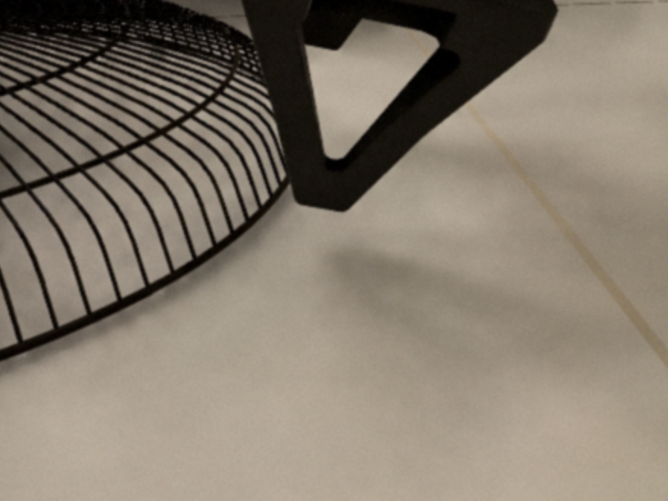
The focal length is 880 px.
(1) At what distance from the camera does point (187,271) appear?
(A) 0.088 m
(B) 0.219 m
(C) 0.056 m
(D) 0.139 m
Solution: B
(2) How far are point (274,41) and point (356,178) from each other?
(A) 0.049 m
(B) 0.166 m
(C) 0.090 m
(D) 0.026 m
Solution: A
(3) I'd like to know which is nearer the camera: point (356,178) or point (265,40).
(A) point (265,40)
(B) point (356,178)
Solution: A
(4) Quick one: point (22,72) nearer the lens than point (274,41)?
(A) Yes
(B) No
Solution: B
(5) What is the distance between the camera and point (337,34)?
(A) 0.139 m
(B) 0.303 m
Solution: B
